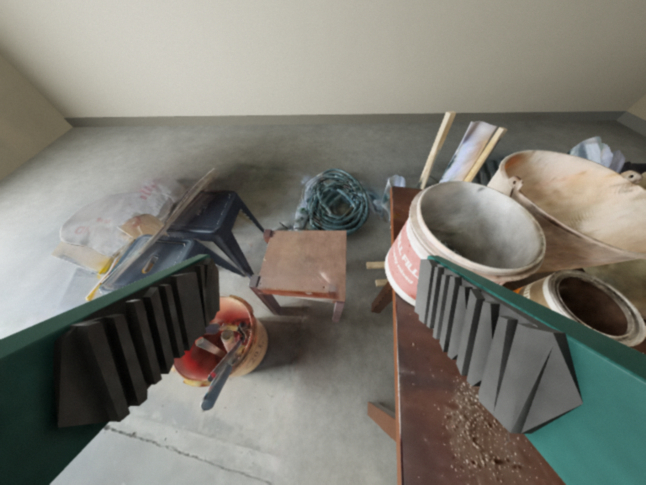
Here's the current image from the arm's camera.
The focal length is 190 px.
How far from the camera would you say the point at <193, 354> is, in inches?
It's 33.2 in away.
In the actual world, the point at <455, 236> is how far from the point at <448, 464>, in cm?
That's roughly 38.1 cm.
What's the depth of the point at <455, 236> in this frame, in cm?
It's roughly 42.7 cm from the lens.
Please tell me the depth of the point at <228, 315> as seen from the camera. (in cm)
I'd estimate 101.2 cm.
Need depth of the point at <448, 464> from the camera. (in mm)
That's 278 mm.
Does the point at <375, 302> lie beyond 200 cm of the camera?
no
